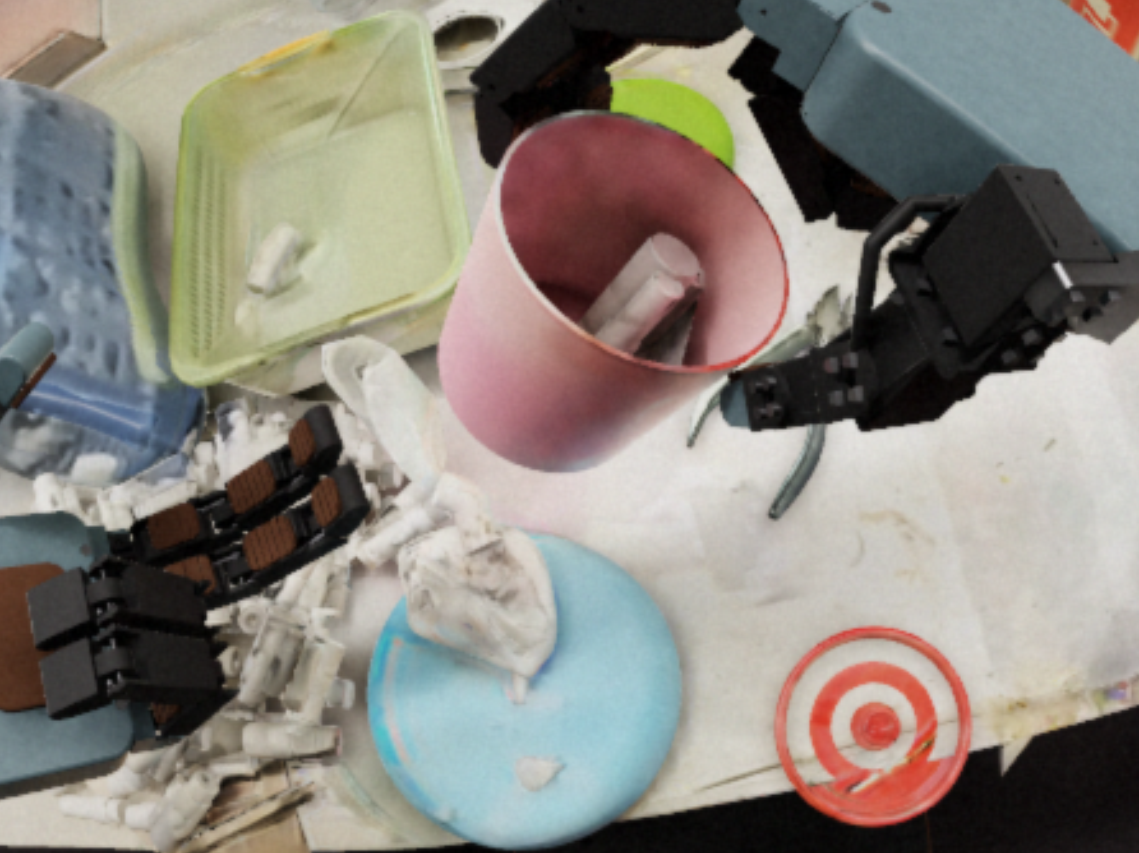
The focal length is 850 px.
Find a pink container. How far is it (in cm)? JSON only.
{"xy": [527, 361], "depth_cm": 23.9}
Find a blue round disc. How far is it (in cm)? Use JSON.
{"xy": [619, 634], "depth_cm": 46.5}
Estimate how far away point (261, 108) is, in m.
0.564
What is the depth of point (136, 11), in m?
0.707
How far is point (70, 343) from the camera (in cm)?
45.5
